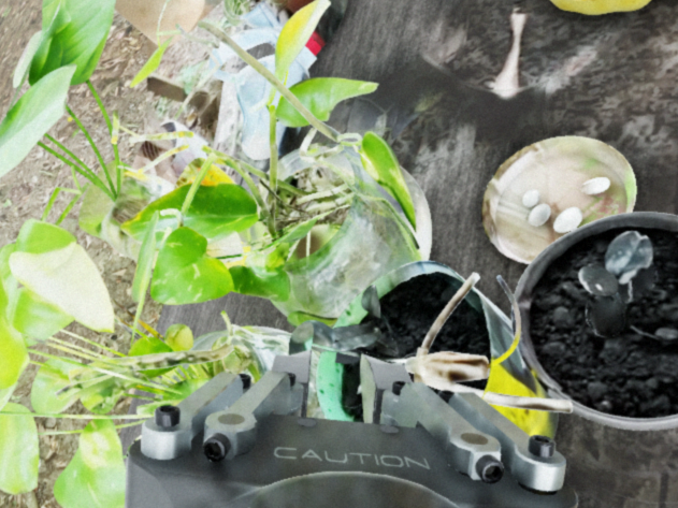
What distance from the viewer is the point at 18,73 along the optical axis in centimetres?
58.8

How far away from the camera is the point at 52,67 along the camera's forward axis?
0.49m

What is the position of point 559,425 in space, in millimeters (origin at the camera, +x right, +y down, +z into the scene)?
(156, 122, 409)

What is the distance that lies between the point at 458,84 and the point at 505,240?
185 mm

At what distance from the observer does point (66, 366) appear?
1.275 feet

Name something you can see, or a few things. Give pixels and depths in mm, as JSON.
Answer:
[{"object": "round pot", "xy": [599, 336], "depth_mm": 324}]

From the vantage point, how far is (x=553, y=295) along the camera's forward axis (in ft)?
1.14

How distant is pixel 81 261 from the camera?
366mm

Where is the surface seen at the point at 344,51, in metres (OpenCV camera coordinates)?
(0.006, -0.246, 0.712)

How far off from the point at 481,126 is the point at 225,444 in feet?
1.60

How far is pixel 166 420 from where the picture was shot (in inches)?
4.44

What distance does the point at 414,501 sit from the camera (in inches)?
3.35

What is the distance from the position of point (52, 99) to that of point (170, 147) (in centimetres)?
166.1

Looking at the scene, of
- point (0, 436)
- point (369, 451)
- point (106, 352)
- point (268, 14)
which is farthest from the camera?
point (106, 352)

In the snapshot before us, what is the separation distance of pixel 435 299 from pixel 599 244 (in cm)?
9.9

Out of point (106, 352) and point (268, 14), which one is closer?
point (268, 14)

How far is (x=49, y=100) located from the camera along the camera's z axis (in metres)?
0.44

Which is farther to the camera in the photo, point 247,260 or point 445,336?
point 247,260
